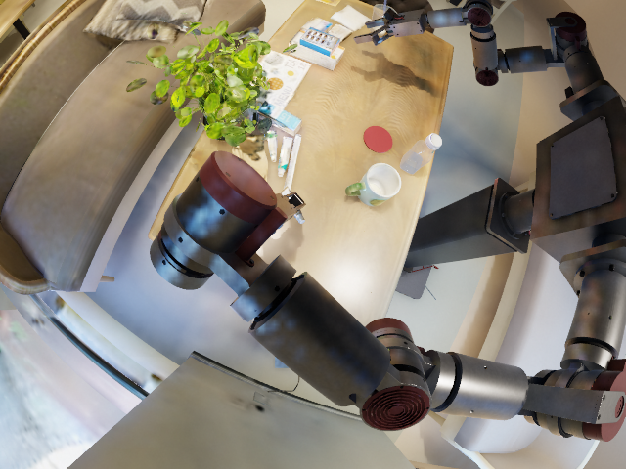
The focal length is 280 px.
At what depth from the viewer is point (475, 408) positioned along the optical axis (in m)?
0.254

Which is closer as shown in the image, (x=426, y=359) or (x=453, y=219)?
(x=426, y=359)

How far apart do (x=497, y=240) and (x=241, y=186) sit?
0.744 meters

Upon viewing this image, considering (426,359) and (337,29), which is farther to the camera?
(337,29)

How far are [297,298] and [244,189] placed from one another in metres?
0.087

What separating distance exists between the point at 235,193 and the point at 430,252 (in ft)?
3.211

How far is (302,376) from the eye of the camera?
212 mm

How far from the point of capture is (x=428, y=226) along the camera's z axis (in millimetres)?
1016

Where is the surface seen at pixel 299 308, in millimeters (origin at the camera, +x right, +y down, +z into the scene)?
(-10, 54, 201)

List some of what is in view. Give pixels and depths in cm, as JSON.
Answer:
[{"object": "clear plastic water bottle", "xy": [412, 163], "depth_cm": 70.2}, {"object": "pill blister card", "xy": [319, 36], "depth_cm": 71.2}, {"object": "green potted plant", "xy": [237, 93], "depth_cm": 47.5}, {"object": "white box", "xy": [304, 53], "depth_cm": 75.5}, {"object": "white wrapped straw", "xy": [290, 177], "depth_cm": 70.3}]

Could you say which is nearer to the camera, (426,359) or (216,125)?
(426,359)

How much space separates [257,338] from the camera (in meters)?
0.209

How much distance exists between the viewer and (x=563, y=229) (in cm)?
38.5

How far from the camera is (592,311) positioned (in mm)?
260

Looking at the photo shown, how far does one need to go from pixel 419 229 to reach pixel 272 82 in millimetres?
783

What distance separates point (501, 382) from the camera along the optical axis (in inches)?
10.24

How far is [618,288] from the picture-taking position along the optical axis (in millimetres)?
240

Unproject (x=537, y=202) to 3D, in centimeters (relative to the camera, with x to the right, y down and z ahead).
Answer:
(49.6, -7.0, 48.3)
